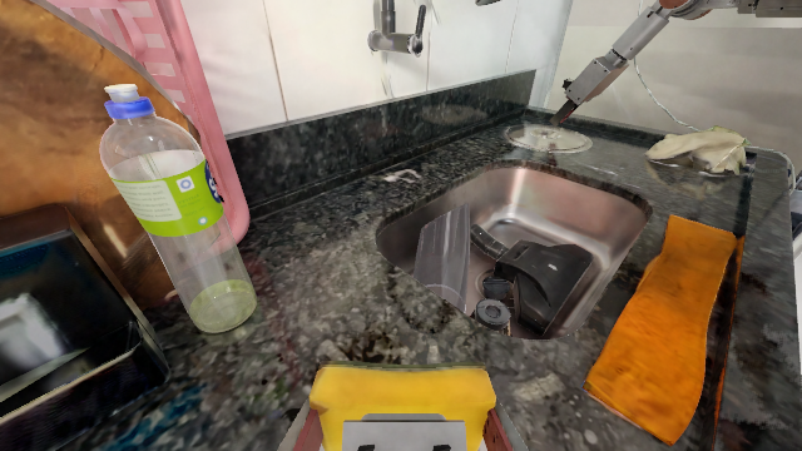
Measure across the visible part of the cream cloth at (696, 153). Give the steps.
True span ≈ 8.0 cm
Edge pixels: (693, 167), (702, 130)
Span in pixels = √((702 - 693)² + (167 - 130)²) = 38 px
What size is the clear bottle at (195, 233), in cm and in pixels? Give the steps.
True span ≈ 22.7 cm
Edge pixels: (110, 85), (245, 319)
Span in pixels = √((245 - 110)² + (319 - 85)²) = 270 px
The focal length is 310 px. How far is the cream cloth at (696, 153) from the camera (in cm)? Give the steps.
Depth = focal length × true span / span in pixels = 310 × 8.0 / 38 = 65.3 cm
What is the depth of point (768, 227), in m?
0.45
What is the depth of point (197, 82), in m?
0.33
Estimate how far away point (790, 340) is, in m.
0.29
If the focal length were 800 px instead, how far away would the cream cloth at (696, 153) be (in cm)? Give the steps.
Depth = focal length × true span / span in pixels = 800 × 8.0 / 38 = 168.4 cm
